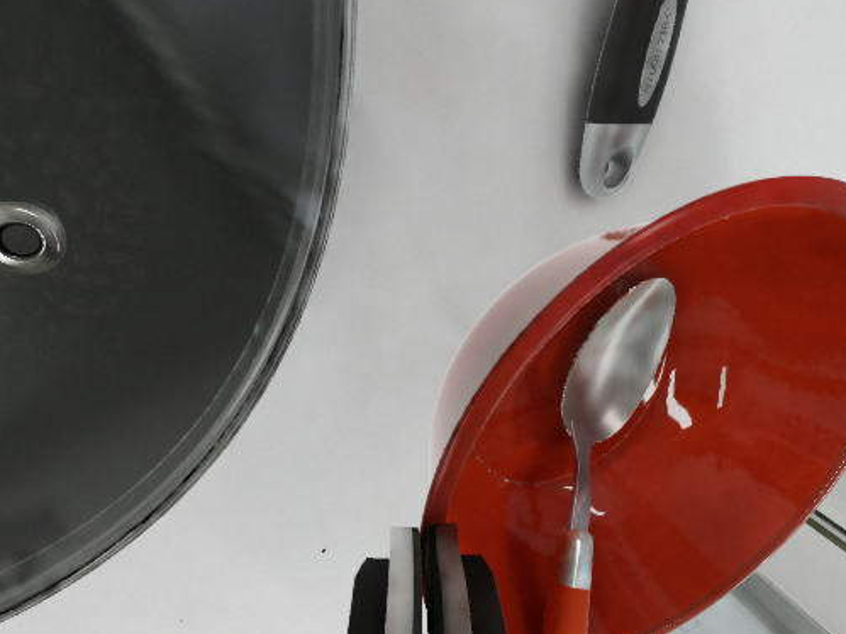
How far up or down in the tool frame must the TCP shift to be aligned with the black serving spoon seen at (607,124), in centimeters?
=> 9.4 up
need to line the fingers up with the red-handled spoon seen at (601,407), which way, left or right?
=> right
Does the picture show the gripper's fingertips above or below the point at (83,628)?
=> above
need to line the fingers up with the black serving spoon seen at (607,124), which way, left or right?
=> right
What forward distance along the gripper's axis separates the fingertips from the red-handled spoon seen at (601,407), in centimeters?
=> 7.2
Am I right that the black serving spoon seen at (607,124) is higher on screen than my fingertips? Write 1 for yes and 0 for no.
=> 1
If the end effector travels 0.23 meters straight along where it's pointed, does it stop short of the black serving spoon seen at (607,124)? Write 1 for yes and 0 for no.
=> 0
